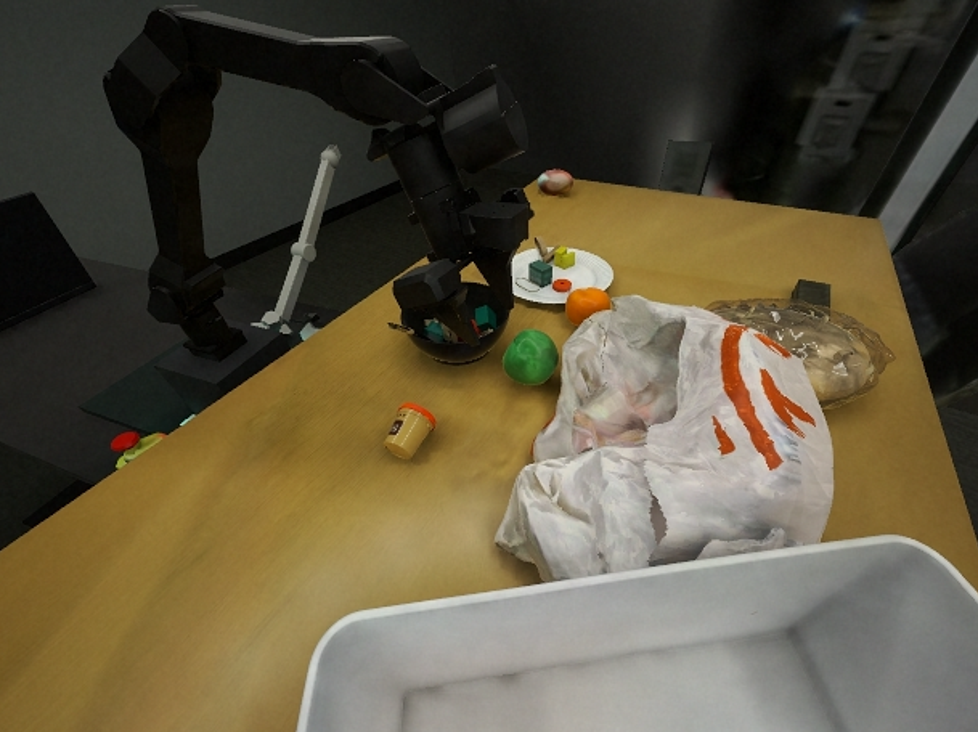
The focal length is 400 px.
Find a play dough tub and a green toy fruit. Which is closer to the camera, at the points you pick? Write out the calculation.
Play dough tub: pixel (402, 437), depth ≈ 47.8 cm
Green toy fruit: pixel (535, 350), depth ≈ 54.1 cm
Compare the depths: 47.8 < 54.1
Answer: play dough tub
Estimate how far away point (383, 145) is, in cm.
37.5
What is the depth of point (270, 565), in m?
0.410
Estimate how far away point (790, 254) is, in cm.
86.5
